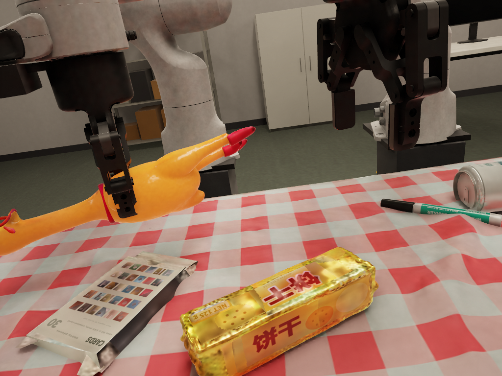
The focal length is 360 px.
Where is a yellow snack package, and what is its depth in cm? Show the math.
Location: (296, 312)
Edges: (188, 354), (375, 273)
Apparent span = √((375 − 188)² + (354 − 273)²) = 204 px
Real span ≈ 17.6 cm
Distance = focal length × real span ÷ apparent span = 360 × 17.6 ÷ 204 = 31.1 cm
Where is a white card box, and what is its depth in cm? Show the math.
Location: (98, 317)
Edges: (61, 355), (185, 259)
Apparent span = √((185 − 61)² + (355 − 259)²) = 157 px
Real span ≈ 16.1 cm
Distance = focal length × real span ÷ apparent span = 360 × 16.1 ÷ 157 = 36.9 cm
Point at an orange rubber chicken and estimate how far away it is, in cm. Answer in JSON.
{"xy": [157, 180], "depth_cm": 39.5}
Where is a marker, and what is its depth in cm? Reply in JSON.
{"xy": [491, 221], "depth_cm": 44.5}
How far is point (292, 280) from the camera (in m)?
0.325
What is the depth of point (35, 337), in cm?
36.1
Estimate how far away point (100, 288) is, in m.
0.422
